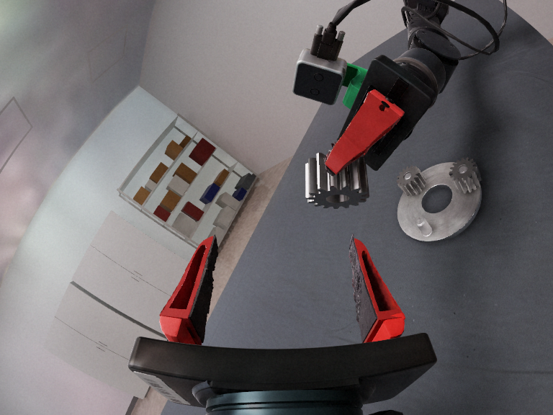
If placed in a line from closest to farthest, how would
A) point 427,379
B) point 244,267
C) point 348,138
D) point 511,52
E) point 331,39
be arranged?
point 348,138 → point 331,39 → point 427,379 → point 511,52 → point 244,267

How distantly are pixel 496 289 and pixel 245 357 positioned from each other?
264 millimetres

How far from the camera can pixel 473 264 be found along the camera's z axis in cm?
21.7

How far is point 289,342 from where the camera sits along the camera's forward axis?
1.239 feet

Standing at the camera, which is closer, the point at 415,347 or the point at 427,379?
the point at 415,347

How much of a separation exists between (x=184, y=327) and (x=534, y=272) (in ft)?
0.993

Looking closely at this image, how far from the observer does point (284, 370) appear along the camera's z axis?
0.214ft

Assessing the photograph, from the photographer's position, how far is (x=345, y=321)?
0.322 meters

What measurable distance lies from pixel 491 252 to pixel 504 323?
0.084m

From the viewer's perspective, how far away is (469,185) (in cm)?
25.4

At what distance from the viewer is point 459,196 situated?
0.274 meters

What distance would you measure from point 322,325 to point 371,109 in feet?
1.047

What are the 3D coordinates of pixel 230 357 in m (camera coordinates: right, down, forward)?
(-0.015, 0.048, 0.068)

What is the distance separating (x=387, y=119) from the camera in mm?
143

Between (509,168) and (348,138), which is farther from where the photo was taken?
(509,168)

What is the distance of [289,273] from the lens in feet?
1.655

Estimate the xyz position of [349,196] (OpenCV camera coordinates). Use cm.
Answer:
(4.7, -0.7, 15.6)
